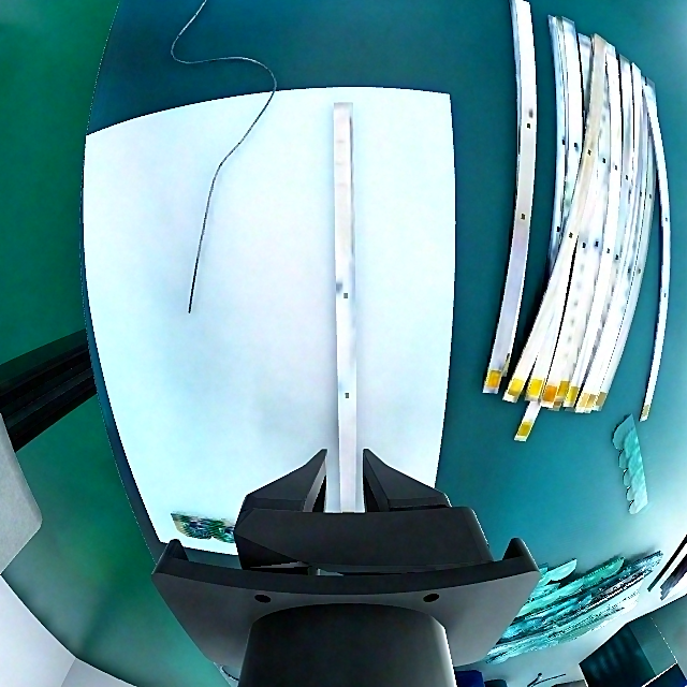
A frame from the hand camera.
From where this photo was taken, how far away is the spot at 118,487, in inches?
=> 44.9 inches.
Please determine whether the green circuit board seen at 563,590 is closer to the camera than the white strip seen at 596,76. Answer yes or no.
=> No.
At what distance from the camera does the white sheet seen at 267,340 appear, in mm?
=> 165 millimeters.
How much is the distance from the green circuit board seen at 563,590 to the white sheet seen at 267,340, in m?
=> 0.354 meters.
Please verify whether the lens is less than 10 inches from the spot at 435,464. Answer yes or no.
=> Yes.
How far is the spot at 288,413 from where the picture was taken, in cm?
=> 17.6 centimeters.
